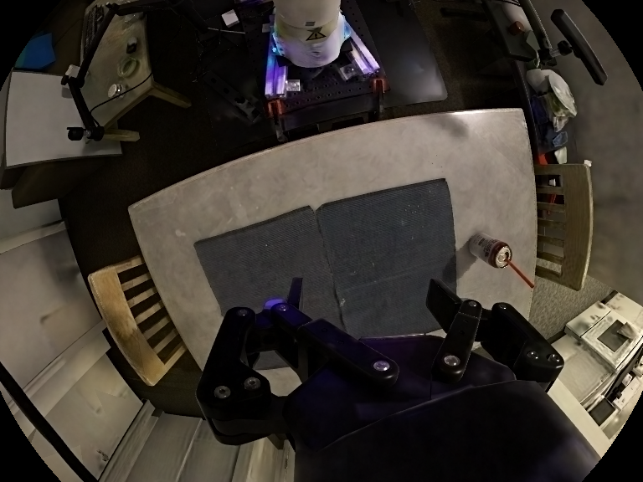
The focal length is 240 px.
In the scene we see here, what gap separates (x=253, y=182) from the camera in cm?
54.4

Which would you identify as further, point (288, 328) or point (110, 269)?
point (110, 269)

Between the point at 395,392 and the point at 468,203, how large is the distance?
2.023 feet

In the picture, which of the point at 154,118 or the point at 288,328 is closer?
the point at 288,328

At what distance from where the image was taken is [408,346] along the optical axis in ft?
0.283

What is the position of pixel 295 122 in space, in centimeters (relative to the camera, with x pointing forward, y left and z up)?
(52.6, 6.2, 27.8)

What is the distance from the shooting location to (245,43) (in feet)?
1.515

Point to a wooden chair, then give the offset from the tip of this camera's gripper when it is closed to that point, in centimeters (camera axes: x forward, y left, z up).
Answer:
[576, 269], offset (31.0, -79.9, -6.1)

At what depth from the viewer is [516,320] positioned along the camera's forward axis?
0.091 metres

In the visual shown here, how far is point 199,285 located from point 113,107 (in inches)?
40.53

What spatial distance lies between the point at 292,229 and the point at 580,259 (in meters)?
0.905

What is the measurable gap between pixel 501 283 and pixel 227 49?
1016mm

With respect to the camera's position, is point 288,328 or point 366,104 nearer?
point 288,328

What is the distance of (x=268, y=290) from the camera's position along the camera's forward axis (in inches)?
24.14

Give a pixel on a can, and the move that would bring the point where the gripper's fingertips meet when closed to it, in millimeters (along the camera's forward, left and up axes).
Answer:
[498, 248], offset (287, -373, 12)

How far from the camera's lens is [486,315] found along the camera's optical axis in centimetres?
10.8

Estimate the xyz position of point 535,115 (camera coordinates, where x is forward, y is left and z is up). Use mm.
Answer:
(709, -982, 575)

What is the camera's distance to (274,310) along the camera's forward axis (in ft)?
0.355

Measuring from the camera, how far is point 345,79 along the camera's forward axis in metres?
0.483
